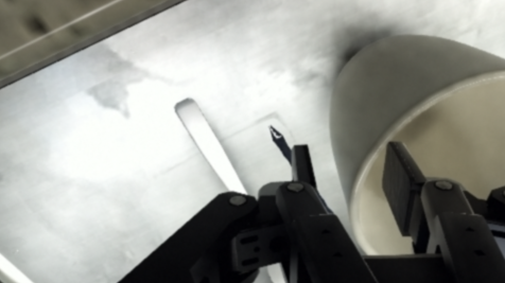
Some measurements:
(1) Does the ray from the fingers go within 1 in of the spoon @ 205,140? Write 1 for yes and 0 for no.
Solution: 0
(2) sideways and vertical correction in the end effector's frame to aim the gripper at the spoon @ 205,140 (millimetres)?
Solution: Left 66 mm and down 11 mm.
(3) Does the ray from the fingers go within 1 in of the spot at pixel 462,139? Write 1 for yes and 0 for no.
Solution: 0
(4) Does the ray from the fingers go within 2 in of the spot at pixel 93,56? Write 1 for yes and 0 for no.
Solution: 0
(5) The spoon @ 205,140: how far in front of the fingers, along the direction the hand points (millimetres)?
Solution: Approximately 54 mm.
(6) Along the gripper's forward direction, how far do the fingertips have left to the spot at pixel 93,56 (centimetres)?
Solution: Approximately 4.7 cm.
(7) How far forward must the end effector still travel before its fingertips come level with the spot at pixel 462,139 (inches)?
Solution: Approximately 1.7 in.
